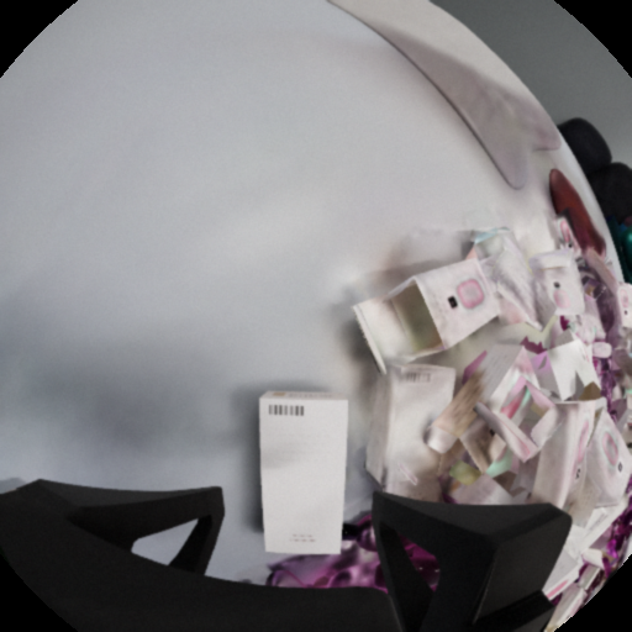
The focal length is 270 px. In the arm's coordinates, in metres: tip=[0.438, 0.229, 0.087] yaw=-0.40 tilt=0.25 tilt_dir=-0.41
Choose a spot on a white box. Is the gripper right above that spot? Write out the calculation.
White box: pixel (319, 467)
Going straight down, the gripper lands at: (281, 464)
Offset right in the image ≈ 0.019 m
Offset up in the image ≈ -0.002 m
Image right, in the arm's axes = (cos(yaw), sin(yaw)) = (cos(-0.40), sin(-0.40)) = (0.921, -0.389)
Image up, in the arm's axes = (-sin(yaw), cos(yaw)) = (0.389, 0.921)
Move = offset right * image right + offset up * image up = 0.019 * (0.921, -0.389) + (-0.002) * (0.389, 0.921) = (0.017, -0.009) m
Goal = tip + move = (0.438, 0.229) + (0.017, -0.009) = (0.455, 0.220) m
Length of the move = sqrt(0.017^2 + (-0.009)^2) = 0.019 m
Lined up (within 0.02 m)? 0.019 < 0.02, so yes
